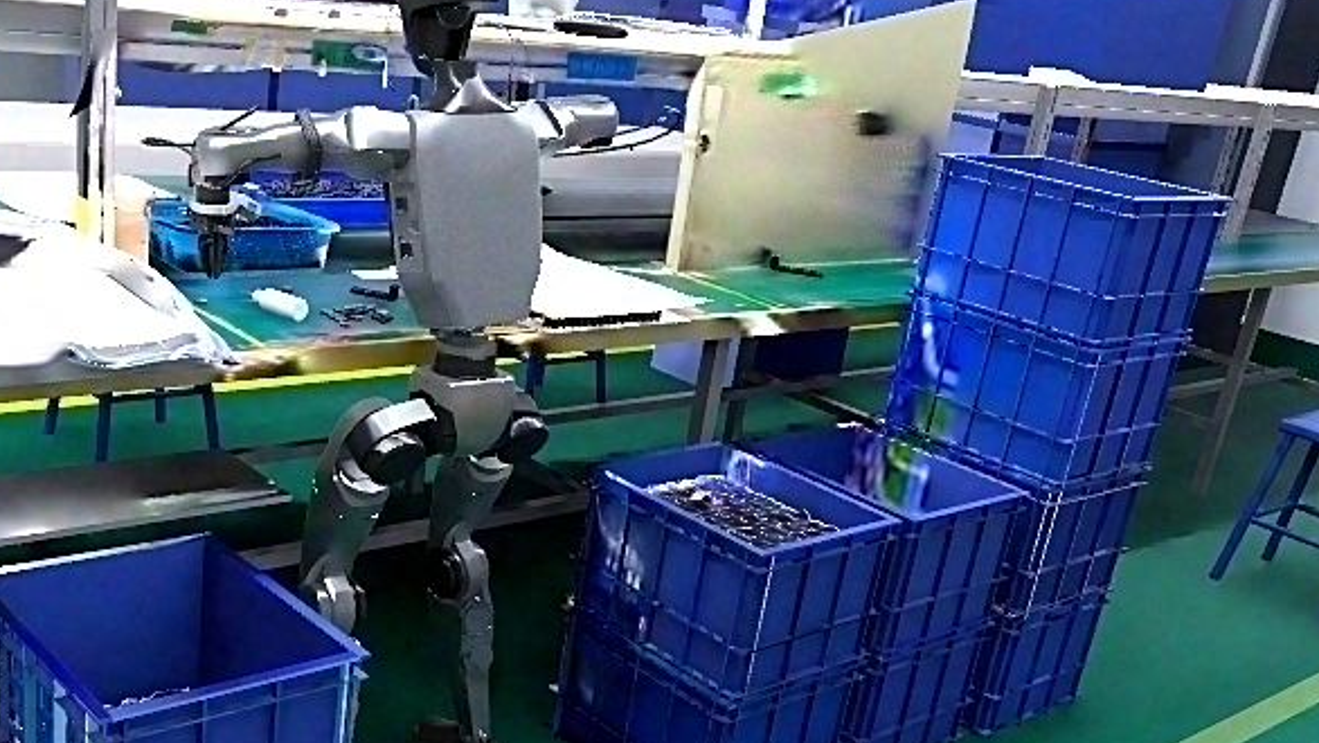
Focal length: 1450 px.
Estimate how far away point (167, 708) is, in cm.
152.6
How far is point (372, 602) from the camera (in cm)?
304.0
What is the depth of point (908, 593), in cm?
248.9
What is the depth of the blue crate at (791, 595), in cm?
245.5
